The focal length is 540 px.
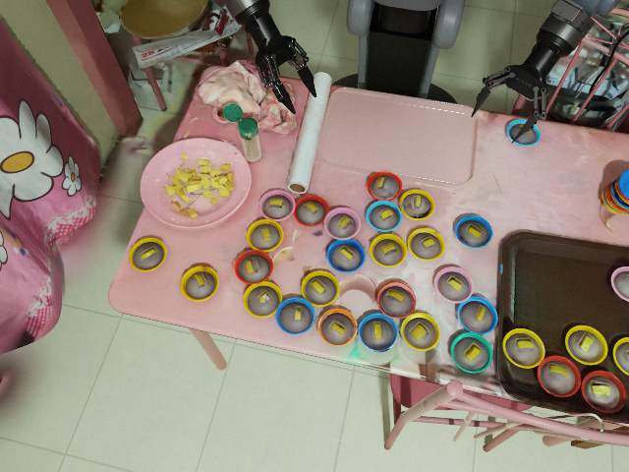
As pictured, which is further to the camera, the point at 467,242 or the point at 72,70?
the point at 72,70

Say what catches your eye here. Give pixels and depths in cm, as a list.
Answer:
- pink plate (222,151): 124.2 cm
- gray food (340,221): 113.8 cm
- gray cake (384,188): 117.3 cm
- red container (252,273): 108.9 cm
- yellow cup (257,295): 106.7 cm
- clear tray (400,137): 127.7 cm

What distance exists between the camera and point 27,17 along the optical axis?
1.59m

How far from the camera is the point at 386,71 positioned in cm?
148.5

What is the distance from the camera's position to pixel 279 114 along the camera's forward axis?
1.28 metres

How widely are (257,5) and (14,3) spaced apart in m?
0.98

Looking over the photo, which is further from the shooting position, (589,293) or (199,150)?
(199,150)

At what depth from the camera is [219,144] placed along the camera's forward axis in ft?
4.09

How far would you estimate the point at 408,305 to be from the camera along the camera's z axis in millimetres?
1062

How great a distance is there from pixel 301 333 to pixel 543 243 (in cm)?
53.7

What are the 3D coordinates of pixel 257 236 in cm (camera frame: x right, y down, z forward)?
(-11.9, 0.1, 112.8)

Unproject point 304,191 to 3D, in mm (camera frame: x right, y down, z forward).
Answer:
(-23, -99, 1197)

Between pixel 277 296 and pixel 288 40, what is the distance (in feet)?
1.60

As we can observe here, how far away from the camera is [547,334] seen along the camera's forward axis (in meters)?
1.06

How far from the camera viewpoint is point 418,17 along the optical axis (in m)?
1.27

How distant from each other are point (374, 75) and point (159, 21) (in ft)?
2.91

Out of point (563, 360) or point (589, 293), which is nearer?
point (563, 360)

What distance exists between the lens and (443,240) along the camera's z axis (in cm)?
112.8
